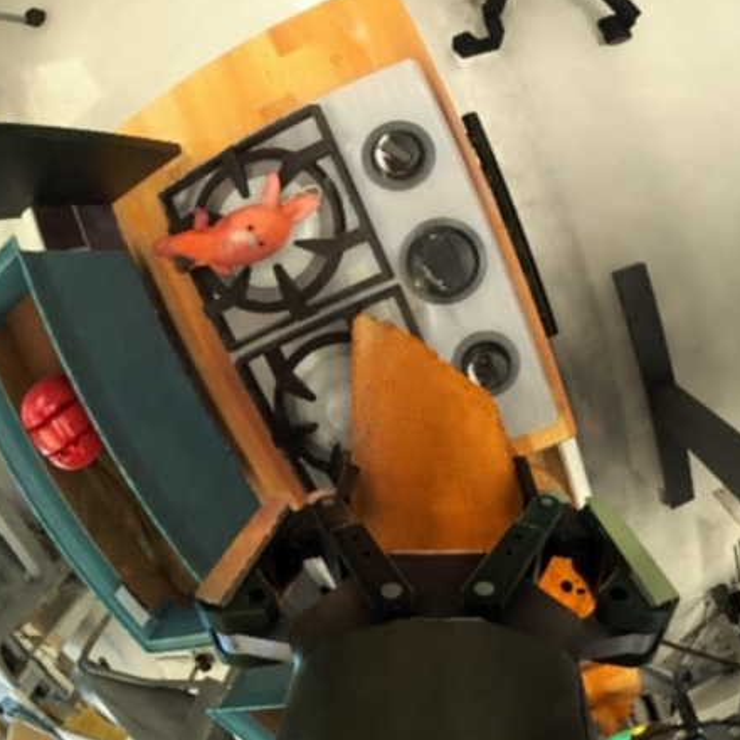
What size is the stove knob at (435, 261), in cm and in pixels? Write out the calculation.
Real size ≈ 4.9 cm
Edge pixels: (405, 261), (479, 261)
Size in the image = 479 - 405 = 74 px
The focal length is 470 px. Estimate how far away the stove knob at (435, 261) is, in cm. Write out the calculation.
Distance from the camera = focal length * real size / size in the image = 470 * 4.9 / 74 = 31.1 cm
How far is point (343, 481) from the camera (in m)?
0.187
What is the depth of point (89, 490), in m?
0.249
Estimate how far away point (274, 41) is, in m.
0.266
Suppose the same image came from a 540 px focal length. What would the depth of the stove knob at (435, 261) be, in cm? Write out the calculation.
Distance from the camera = focal length * real size / size in the image = 540 * 4.9 / 74 = 35.8 cm
